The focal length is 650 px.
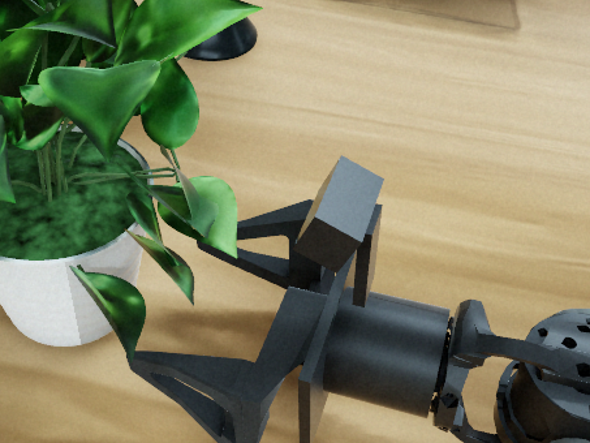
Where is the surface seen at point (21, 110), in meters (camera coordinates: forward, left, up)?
(0.262, 0.111, 0.045)

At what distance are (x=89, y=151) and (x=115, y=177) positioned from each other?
0.092 feet

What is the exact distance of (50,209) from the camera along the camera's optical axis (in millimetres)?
331

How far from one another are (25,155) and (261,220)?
0.136 metres

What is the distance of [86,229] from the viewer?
0.325 m

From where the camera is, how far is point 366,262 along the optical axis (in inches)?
11.33

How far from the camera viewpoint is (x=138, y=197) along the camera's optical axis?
1.003ft

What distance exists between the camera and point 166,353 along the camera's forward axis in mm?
322

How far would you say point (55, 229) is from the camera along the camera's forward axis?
322mm

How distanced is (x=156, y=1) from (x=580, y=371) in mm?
246

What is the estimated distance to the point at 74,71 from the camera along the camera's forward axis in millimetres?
247

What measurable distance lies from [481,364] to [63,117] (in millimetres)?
226

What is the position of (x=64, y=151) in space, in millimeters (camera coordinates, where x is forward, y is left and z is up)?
(363, 130, 39)

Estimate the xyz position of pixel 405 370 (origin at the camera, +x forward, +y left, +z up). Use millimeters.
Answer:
(311, -53, -71)

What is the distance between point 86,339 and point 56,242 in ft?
0.288

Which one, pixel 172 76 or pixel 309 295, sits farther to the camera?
pixel 172 76

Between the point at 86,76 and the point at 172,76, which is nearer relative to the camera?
the point at 86,76

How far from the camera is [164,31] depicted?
27.1 cm

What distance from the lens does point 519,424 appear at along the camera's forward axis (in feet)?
1.050

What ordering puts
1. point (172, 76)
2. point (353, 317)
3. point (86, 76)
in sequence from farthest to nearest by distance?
point (172, 76)
point (353, 317)
point (86, 76)

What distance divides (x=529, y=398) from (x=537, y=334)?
30mm

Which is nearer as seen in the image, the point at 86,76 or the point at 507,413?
the point at 86,76

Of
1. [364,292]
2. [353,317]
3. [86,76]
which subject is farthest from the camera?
[353,317]
